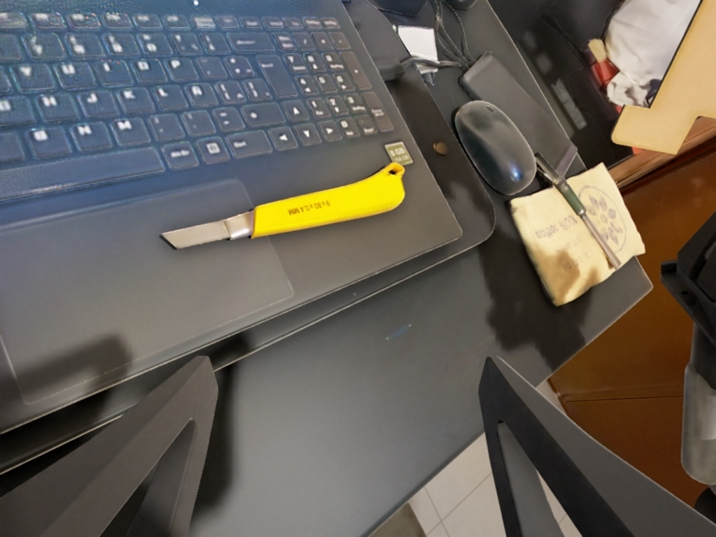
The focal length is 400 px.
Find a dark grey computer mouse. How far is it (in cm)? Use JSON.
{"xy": [513, 159], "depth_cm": 36.6}
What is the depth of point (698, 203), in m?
0.910
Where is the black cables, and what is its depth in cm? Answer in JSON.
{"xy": [439, 12], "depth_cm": 43.3}
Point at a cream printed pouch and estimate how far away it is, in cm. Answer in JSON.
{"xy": [552, 223], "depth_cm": 38.0}
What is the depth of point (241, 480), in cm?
21.3
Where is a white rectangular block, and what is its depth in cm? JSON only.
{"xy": [410, 35], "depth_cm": 37.2}
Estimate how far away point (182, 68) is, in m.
0.239
